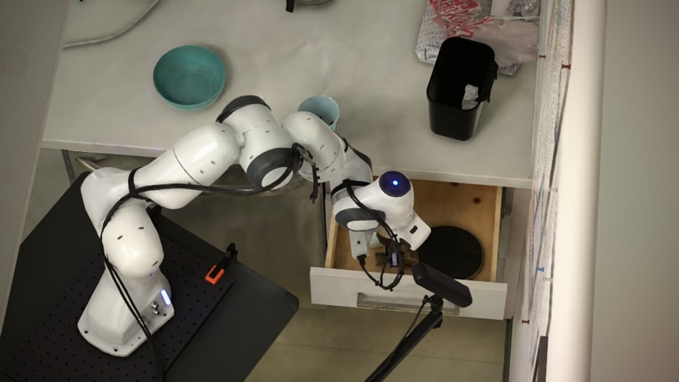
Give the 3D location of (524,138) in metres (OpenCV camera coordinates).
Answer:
(0.432, -0.121, 4.477)

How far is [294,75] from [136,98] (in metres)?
0.38

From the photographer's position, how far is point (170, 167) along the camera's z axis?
3857mm

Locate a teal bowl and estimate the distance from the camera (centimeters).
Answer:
[198,89], 455.5 centimeters

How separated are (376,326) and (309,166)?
1.29m

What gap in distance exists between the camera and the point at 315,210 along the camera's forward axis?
467.9cm

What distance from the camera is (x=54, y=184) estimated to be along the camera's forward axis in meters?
4.69

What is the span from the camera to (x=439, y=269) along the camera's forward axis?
4468 mm

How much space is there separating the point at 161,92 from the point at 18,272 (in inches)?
22.04

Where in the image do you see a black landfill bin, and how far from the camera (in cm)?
(467, 58), 447.1 cm

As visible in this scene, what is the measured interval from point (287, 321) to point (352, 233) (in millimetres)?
257

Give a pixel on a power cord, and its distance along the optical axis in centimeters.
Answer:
(71, 44), 461.2 centimeters

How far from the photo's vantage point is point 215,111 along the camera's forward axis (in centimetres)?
452.6

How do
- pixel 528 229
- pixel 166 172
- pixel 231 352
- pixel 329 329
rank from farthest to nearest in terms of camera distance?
pixel 329 329
pixel 528 229
pixel 231 352
pixel 166 172

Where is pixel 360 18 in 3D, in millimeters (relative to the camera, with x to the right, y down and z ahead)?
(51, -419, 4653)

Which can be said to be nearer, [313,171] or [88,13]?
[313,171]

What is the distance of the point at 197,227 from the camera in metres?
4.82

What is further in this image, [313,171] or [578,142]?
[313,171]

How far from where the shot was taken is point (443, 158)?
4.45 meters

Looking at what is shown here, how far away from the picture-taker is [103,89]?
14.968 ft
